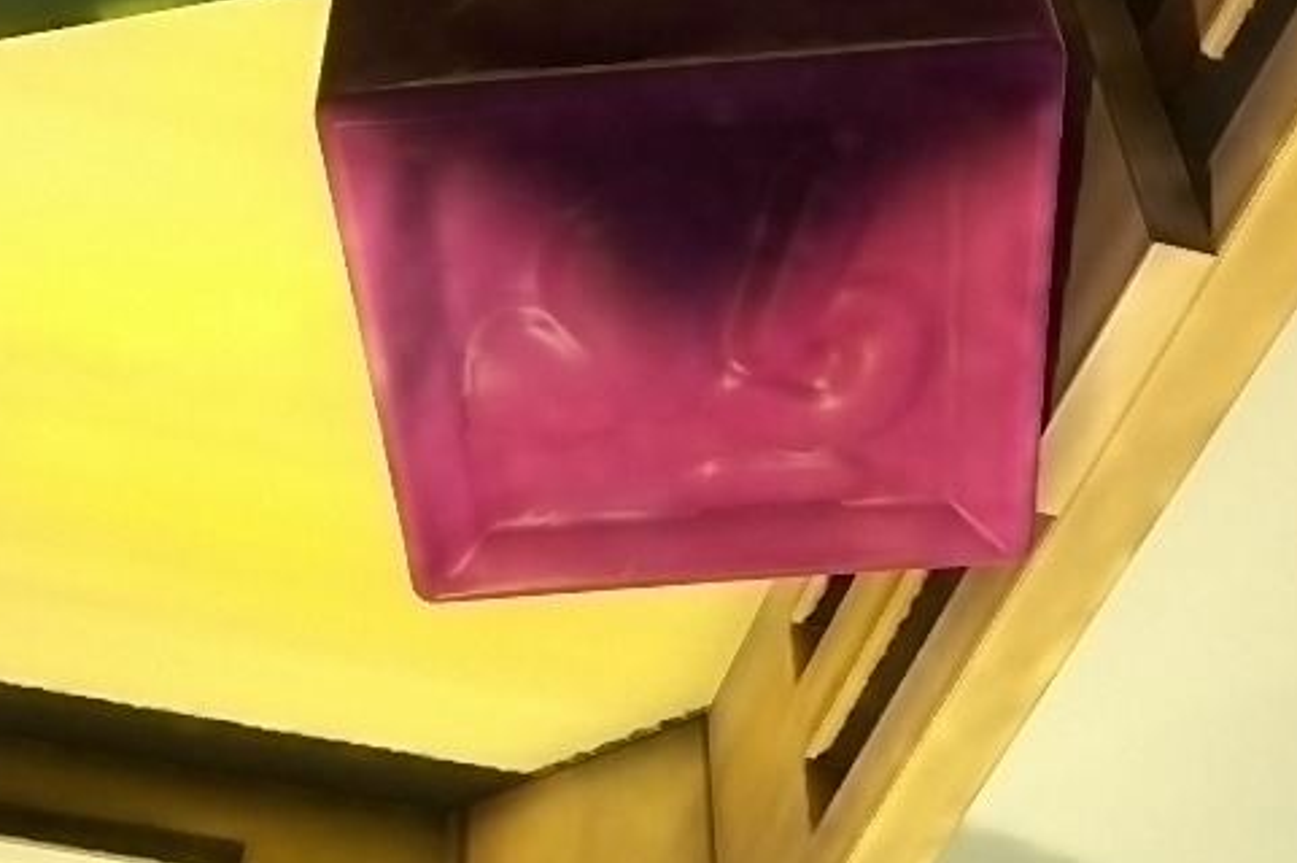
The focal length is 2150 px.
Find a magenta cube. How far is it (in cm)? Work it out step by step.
Location: (683, 349)
Edge pixels: (332, 195), (1062, 134)
Apparent size = √((1062 − 332)² + (195 − 134)²) = 733 px
True size ≈ 5.3 cm
Distance = focal length × true size ÷ apparent size = 2150 × 5.3 ÷ 733 = 15.5 cm
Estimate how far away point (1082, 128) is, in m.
0.185
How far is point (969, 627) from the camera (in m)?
0.200
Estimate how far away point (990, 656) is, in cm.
19.8
